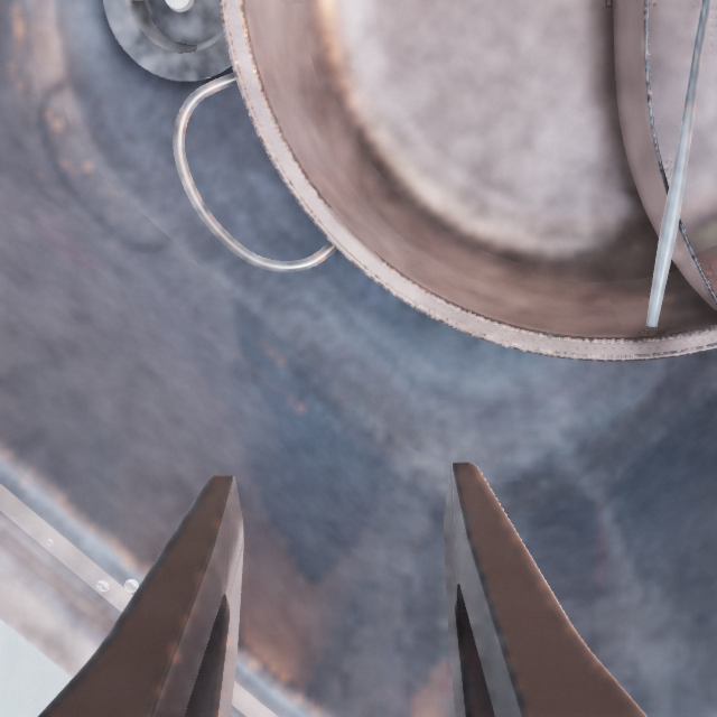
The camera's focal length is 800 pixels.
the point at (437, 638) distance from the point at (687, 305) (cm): 17.2
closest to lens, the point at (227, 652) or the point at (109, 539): point at (227, 652)
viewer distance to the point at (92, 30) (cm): 37.8
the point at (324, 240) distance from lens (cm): 39.9
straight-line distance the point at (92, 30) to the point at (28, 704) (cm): 29.3
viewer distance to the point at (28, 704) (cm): 25.7
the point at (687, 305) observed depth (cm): 33.8
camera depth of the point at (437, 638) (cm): 30.1
